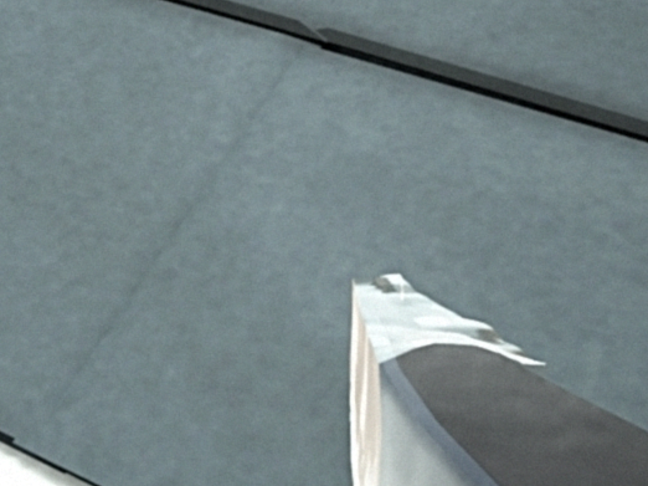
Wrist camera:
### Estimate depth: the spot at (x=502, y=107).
0.210 m.

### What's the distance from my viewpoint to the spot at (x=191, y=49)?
0.227 m.

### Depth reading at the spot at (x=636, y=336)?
0.183 m.

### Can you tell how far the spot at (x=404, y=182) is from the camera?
0.204 m.

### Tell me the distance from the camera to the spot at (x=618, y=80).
0.210 m.

